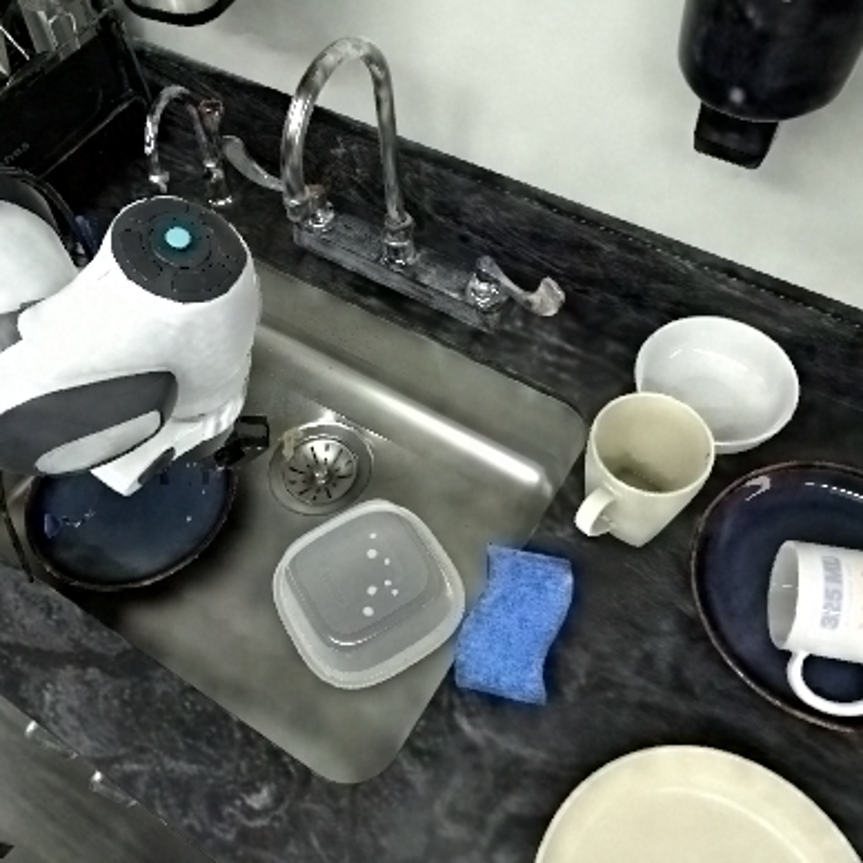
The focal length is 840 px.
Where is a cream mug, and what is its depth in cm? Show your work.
Location: (655, 450)
Opposite edges: (629, 544), (663, 394)
Size in the image = √((663 − 629)² + (544 − 394)²) = 154 px
True size ≈ 13.1 cm
Depth = focal length × true size / size in the image = 840 × 13.1 / 154 = 71.5 cm
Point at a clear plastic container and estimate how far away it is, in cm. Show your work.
Location: (390, 612)
Opposite edges: (291, 638), (444, 550)
Size in the image = √((444 − 291)² + (638 − 550)²) = 177 px
True size ≈ 17.6 cm
Depth = focal length × true size / size in the image = 840 × 17.6 / 177 = 83.5 cm
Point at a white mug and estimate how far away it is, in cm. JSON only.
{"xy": [824, 594], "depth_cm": 59.1}
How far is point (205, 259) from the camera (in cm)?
44.4
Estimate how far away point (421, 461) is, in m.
0.933
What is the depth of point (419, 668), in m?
0.810
